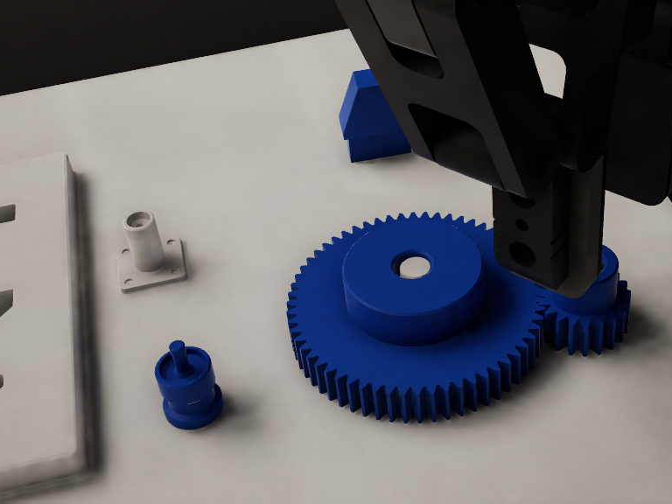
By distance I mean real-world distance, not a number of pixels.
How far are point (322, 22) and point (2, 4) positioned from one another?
5.05 inches

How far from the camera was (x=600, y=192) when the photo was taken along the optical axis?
227mm

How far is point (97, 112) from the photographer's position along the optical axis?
370 millimetres

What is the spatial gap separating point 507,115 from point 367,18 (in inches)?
1.06

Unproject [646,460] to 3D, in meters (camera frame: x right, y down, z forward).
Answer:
(0.067, 0.045, 0.248)

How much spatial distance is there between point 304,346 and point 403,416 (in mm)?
29

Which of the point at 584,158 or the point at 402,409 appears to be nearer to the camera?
the point at 584,158

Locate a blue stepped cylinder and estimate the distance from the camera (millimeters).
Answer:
(183, 365), 261 millimeters

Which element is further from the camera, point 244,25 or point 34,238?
point 244,25

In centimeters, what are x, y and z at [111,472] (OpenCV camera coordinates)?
(-5.1, 5.0, 26.1)

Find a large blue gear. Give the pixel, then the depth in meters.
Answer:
(370, 332), 0.269 meters

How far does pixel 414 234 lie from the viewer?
0.279 meters

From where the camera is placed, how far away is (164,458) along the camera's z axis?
263mm

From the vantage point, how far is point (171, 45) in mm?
408

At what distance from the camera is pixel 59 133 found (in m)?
0.364

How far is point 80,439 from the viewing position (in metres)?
0.263

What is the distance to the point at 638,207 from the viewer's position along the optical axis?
12.16 inches

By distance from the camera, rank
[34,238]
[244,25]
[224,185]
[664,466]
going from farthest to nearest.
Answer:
[244,25], [224,185], [34,238], [664,466]

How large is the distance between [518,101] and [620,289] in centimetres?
10.4
